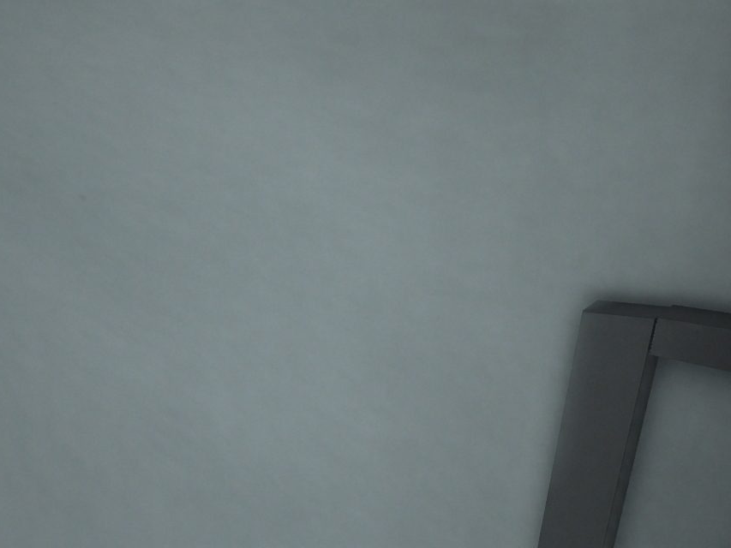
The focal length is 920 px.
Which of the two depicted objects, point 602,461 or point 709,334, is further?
point 602,461

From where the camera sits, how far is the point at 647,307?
19.5cm

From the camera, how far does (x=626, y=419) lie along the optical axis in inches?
7.85

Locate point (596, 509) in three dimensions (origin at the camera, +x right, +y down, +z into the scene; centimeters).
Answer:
(5.4, 5.5, 21.2)

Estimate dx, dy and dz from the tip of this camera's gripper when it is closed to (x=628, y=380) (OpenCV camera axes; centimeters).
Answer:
(6.1, 0.9, 13.2)

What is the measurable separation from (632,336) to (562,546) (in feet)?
0.20

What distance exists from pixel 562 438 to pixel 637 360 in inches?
1.18

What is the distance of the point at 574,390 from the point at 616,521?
0.04 meters

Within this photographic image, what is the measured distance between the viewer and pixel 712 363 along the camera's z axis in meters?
0.18

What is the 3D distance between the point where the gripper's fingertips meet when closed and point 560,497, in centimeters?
16.6

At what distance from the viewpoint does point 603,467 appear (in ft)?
0.68

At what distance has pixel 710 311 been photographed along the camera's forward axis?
18.7 centimetres

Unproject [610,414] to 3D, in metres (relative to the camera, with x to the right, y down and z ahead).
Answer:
(0.054, 0.031, 0.202)

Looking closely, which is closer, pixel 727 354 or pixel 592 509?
pixel 727 354

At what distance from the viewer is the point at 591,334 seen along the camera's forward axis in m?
0.20

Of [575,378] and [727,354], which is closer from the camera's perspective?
[727,354]

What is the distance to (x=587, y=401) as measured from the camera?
20.5 cm

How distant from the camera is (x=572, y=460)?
0.21 meters

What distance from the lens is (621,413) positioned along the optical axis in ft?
0.66

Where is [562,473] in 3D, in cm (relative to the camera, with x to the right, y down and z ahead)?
(4.7, 4.7, 21.5)
